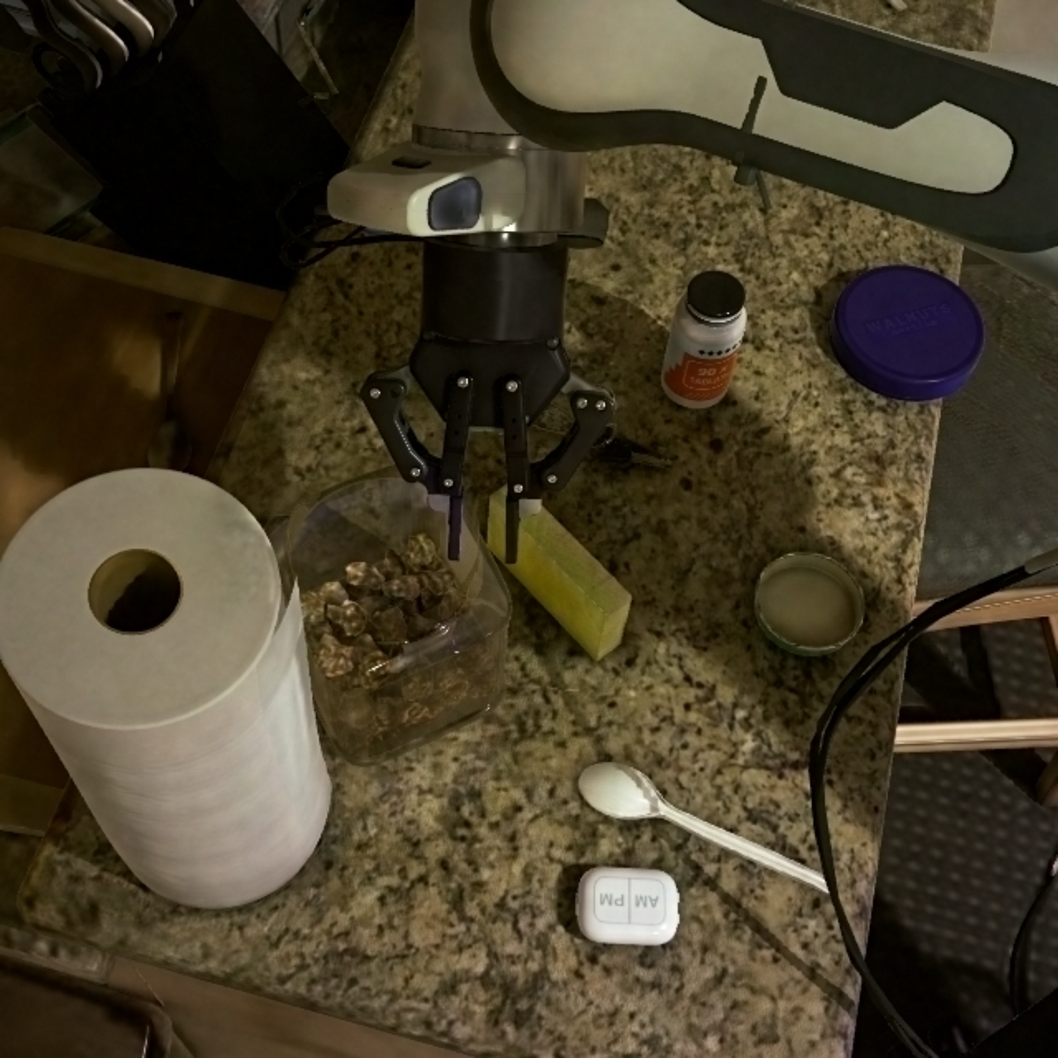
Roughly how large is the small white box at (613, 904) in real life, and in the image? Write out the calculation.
True size ≈ 6.1 cm
Edge pixels: (575, 903), (677, 908)
Size in pixels = √((677 - 575)² + (908 - 903)²) = 102 px
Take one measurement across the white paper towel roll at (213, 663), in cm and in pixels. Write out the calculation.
True size ≈ 13.1 cm
Edge pixels: (59, 756), (302, 611)
Size in pixels = √((302 - 59)² + (756 - 611)²) = 283 px
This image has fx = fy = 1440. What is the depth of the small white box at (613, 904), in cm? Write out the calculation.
Depth = focal length × true size / size in pixels = 1440 × 6.1 / 102 = 86.1 cm
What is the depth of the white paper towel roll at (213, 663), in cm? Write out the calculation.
Depth = focal length × true size / size in pixels = 1440 × 13.1 / 283 = 66.7 cm
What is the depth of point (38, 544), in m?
0.658
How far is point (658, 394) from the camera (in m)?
1.066
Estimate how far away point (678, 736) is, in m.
0.929
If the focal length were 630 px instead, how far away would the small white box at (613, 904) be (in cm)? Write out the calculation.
Depth = focal length × true size / size in pixels = 630 × 6.1 / 102 = 37.7 cm
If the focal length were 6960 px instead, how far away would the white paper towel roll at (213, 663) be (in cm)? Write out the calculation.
Depth = focal length × true size / size in pixels = 6960 × 13.1 / 283 = 322.2 cm
